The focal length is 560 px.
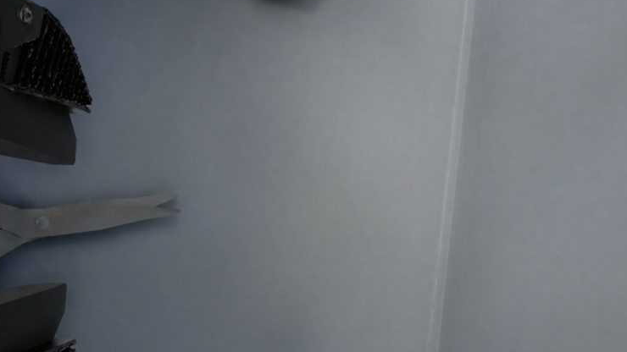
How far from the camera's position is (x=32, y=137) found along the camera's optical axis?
0.15m

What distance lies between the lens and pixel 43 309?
0.16 m

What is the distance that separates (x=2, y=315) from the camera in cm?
13.3

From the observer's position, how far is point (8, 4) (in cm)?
12.8

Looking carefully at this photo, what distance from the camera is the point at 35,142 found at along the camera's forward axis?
14.9cm

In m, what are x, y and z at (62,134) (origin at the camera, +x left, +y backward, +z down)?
(0.079, -0.171, -0.013)

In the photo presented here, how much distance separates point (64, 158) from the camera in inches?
6.87

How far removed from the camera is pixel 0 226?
190 mm

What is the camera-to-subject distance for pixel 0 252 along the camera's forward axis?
191mm

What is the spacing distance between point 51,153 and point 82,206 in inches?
2.14

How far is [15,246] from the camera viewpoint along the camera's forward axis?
0.20m

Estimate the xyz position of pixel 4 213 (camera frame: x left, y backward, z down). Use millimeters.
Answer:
(109, -191, 13)

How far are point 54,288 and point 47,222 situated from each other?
40mm

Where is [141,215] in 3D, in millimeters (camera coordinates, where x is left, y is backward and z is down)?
(71, -229, 16)

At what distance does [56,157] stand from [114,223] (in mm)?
59
